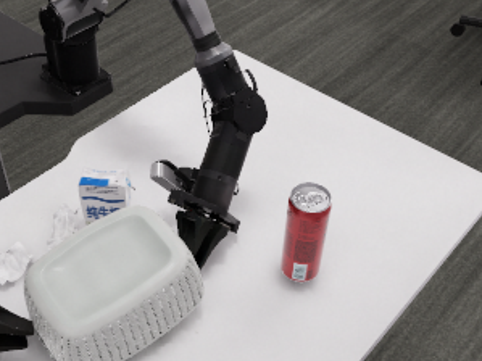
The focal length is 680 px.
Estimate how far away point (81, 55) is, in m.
1.160
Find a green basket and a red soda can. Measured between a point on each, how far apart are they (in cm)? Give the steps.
Green basket: pixel (108, 284), depth ≈ 80.2 cm
Red soda can: pixel (310, 245), depth ≈ 89.7 cm
Gap across the image ≈ 24.9 cm
Depth gap = 89.7 - 80.2 = 9.5 cm
Distance = sqrt(gap across the image^2 + depth gap^2) = sqrt(24.9^2 + 9.5^2) = 26.7 cm
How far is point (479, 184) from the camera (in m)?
1.117
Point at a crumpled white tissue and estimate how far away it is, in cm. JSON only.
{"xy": [4, 273], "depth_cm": 93.4}
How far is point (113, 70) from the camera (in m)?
2.590
